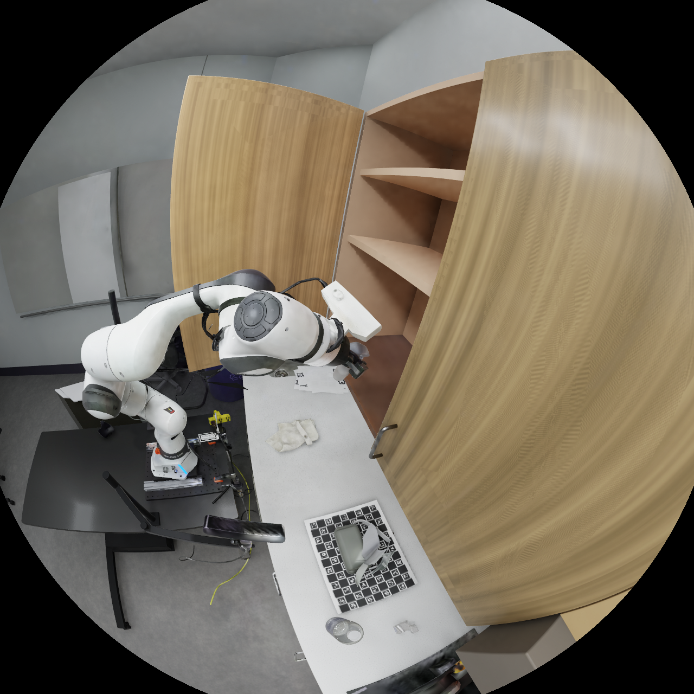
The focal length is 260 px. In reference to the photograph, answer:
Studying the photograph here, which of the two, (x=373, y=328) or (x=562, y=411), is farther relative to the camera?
(x=373, y=328)

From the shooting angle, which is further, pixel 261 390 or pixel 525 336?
pixel 261 390

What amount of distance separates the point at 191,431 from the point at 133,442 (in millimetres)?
325

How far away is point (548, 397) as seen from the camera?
194 mm

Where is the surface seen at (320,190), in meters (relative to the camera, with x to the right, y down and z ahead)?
(-0.068, -0.407, 0.584)

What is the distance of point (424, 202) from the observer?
713mm

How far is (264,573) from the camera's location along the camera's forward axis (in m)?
1.11

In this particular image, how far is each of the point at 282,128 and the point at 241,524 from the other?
2.852ft

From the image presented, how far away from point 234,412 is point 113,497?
60.35 inches

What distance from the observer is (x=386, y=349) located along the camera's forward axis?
2.960 ft

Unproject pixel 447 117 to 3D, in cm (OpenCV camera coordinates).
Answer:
(22.4, -51.1, 38.1)

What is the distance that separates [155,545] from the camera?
899 mm

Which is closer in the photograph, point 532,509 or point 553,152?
point 553,152

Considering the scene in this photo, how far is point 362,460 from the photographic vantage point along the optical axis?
3.516 feet

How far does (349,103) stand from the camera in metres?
1.18

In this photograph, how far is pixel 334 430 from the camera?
1192 mm

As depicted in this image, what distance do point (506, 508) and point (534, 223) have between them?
32.0cm
